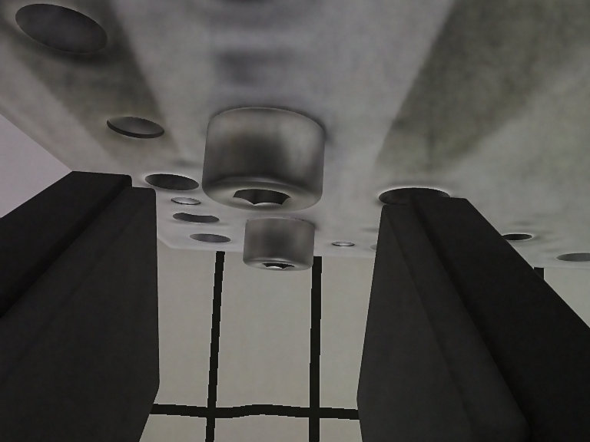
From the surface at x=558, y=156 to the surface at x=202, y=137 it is 42 mm.
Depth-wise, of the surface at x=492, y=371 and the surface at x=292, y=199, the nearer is the surface at x=492, y=371.
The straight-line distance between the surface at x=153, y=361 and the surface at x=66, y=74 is 33 mm.
